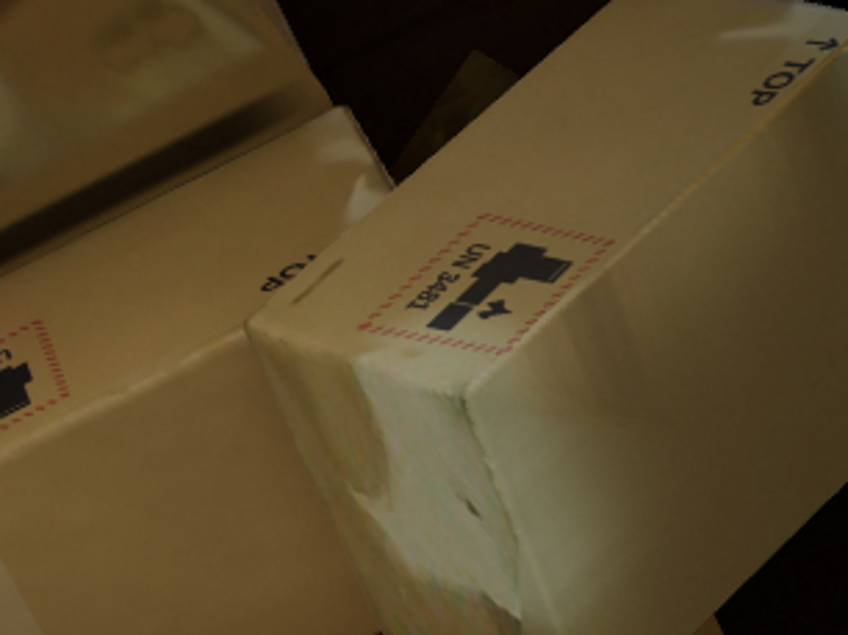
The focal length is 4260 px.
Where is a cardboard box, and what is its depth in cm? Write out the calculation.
Location: (685, 336)
Endpoints: (452, 138), (795, 532)
Size in the image = √((795 − 452)² + (532 − 138)²) = 522 px
Actual size ≈ 26.2 cm
Depth = focal length × actual size / size in the image = 4260 × 26.2 / 522 = 213.8 cm
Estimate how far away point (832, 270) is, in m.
2.123
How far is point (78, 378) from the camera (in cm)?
218.8
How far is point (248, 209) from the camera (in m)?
2.251
